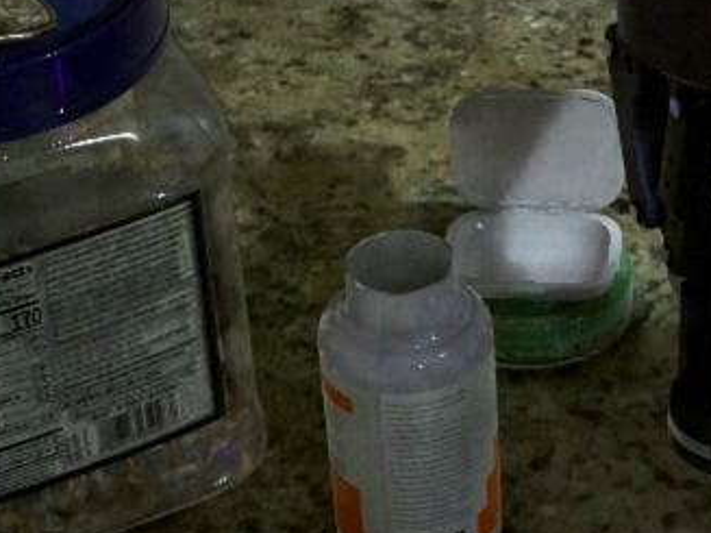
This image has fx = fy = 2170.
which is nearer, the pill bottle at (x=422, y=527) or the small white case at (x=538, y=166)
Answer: The pill bottle
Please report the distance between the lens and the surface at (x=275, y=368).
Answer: 738 millimetres
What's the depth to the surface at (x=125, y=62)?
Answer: 595 millimetres
